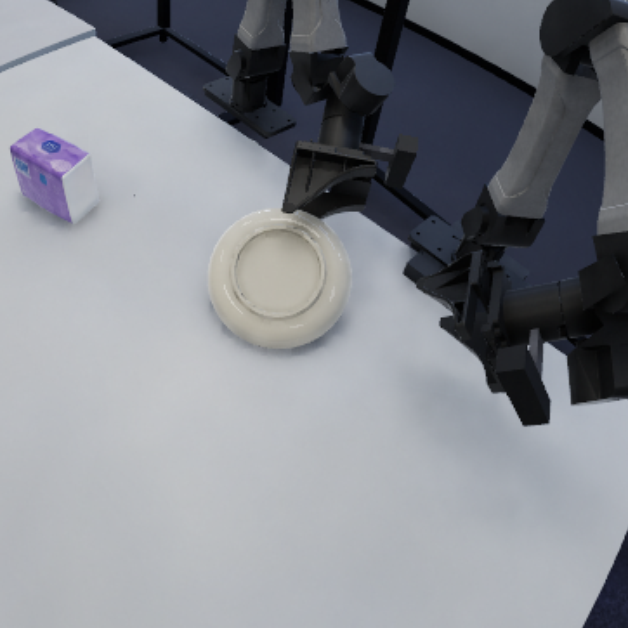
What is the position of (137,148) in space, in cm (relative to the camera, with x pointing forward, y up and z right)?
(81.6, 27.4, -30.5)

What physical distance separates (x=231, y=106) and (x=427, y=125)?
5.546 feet

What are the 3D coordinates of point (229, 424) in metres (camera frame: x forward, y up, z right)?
(0.569, -0.125, -0.094)

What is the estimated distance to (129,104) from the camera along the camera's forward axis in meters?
0.887

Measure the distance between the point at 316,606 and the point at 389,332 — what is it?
0.354 m

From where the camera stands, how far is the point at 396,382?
0.627m

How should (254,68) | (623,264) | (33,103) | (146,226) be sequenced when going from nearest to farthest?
(623,264)
(146,226)
(254,68)
(33,103)

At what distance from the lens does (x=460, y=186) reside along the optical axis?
2066mm

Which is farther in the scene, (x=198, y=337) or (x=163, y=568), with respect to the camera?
(x=198, y=337)

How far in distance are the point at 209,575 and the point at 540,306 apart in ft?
1.349

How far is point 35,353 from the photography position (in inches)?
22.69

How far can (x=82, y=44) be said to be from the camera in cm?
101.1

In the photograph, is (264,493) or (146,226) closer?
(264,493)

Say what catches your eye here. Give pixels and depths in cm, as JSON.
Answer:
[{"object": "white plate", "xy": [259, 271], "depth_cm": 61.6}]

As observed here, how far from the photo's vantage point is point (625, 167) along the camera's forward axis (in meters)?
0.349

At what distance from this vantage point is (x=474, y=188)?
207.3cm

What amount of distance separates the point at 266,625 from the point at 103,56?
1.107 meters

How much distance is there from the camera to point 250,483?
0.533m
